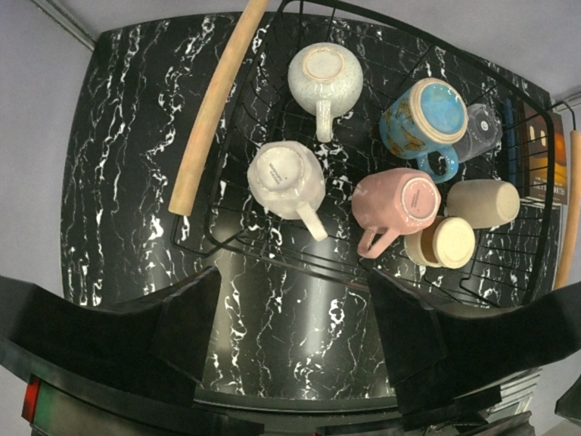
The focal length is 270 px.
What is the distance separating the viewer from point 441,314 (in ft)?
0.233

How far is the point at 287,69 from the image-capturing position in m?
0.393

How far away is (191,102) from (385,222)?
1.148ft

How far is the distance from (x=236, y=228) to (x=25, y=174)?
434 millimetres

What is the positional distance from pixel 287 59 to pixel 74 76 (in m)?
0.476

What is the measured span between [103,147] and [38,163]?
163mm

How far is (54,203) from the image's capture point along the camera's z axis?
0.410m

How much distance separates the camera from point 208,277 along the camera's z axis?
12.5cm

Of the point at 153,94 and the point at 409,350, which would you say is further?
the point at 153,94

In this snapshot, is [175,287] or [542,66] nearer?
[175,287]

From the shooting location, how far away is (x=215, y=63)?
391mm

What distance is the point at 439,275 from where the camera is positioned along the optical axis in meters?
0.403

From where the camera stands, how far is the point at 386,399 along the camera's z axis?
16.41 inches

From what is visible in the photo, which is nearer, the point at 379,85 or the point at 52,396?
the point at 52,396

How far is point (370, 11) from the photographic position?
24.0cm

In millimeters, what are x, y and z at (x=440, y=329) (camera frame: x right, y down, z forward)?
(47, 35, 70)

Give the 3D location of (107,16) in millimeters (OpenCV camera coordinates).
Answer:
(-381, -420, 348)
